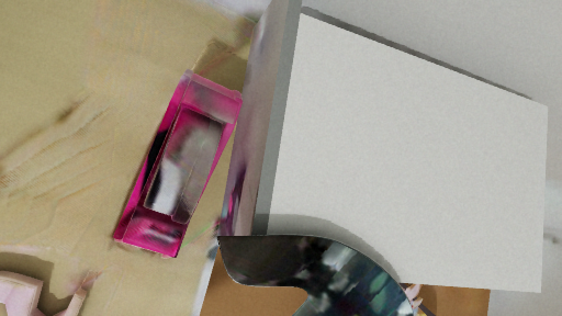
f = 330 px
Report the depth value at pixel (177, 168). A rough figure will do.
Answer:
23 centimeters.
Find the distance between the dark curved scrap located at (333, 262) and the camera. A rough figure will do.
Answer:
25 centimeters.
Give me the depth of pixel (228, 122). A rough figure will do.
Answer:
26 centimeters.
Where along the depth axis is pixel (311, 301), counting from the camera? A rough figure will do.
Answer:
26 centimeters.
